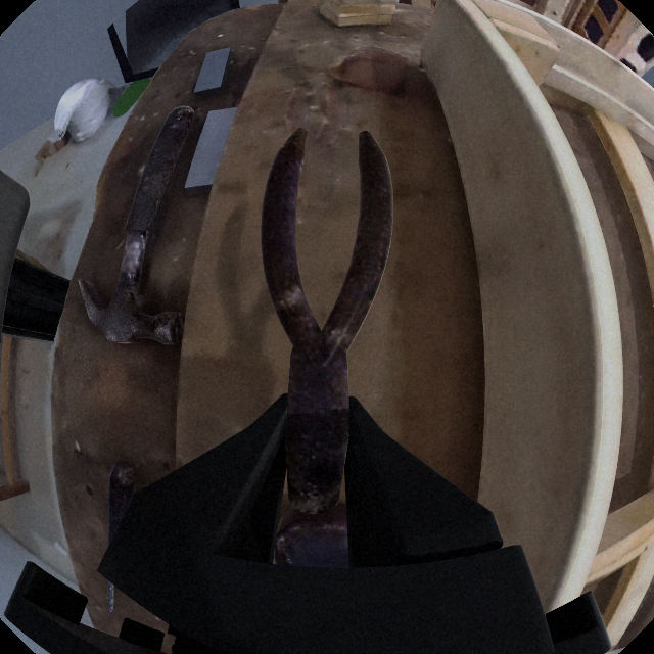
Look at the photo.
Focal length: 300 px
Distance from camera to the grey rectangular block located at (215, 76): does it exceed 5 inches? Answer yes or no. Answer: yes
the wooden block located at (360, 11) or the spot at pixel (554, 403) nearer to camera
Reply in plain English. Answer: Of the wooden block located at (360, 11) and the spot at pixel (554, 403), the lower depth value goes to the spot at pixel (554, 403).
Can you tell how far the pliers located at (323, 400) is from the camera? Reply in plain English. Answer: The estimated depth of the pliers located at (323, 400) from the camera is 3.9 inches.
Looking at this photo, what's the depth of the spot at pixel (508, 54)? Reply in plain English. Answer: The spot at pixel (508, 54) lies at roughly 4.4 inches from the camera.
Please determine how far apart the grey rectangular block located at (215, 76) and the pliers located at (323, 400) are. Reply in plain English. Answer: Measured in 3D, the distance from the grey rectangular block located at (215, 76) to the pliers located at (323, 400) is 15.7 inches.
